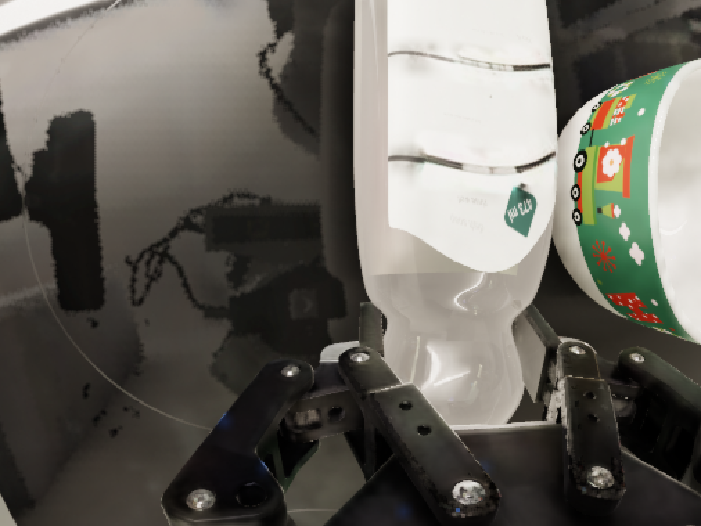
From where the camera stands, is point (617, 100) or point (517, 118) closer?
=> Point (517, 118).
From where the camera stands, is point (643, 429) or point (9, 440) closer?
=> Point (643, 429).
From where the camera stands, is point (24, 397) or point (554, 465) closer?
=> Point (554, 465).
Find the distance between point (693, 182) and the camera. Roughly is fine.
=> About 21 centimetres.
